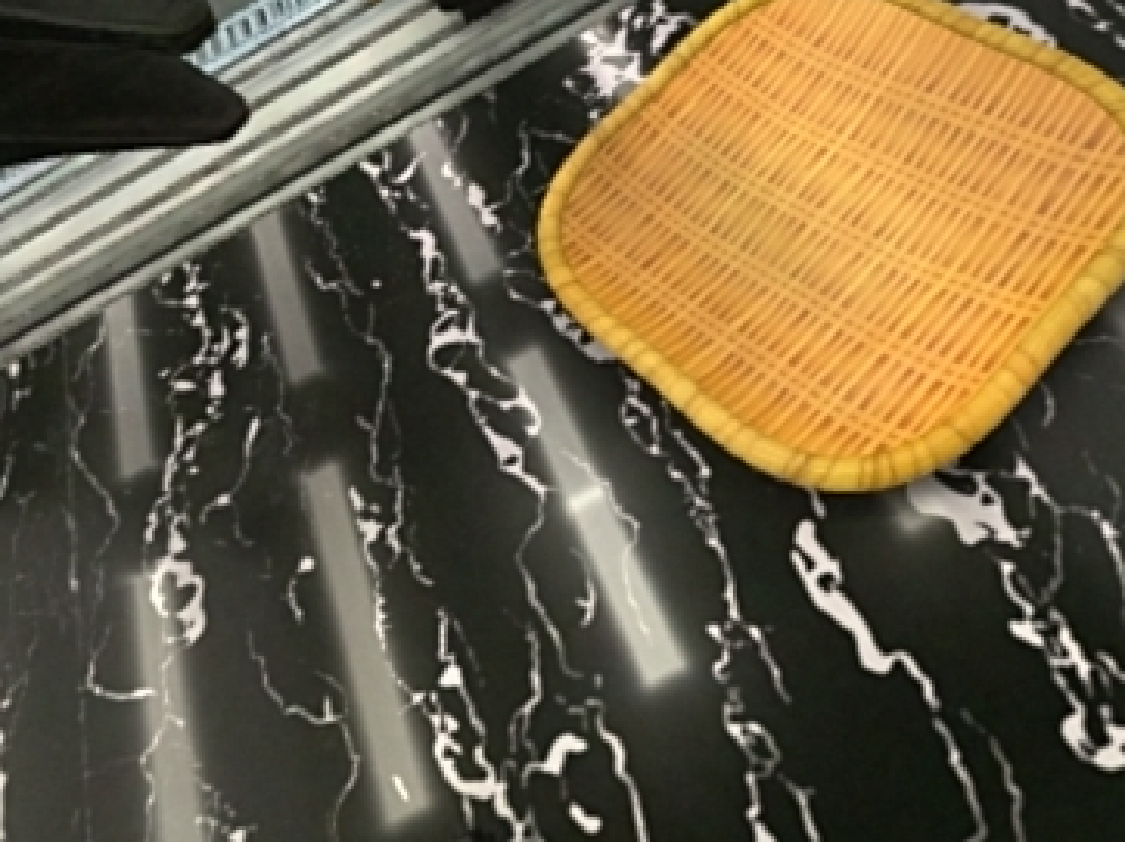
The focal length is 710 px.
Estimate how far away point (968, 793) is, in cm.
21.2
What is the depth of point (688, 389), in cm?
25.6
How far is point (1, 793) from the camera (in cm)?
29.4
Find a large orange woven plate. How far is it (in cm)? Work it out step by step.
Position in the image: (775, 228)
Endpoints: (678, 409), (1011, 31)
Apparent size = sqrt((1011 - 678)^2 + (409 - 31)^2) = 504 px
Real size: about 20.0 cm
Distance from the camera = focal length * real size / apparent size = 710 * 20.0 / 504 = 28.2 cm
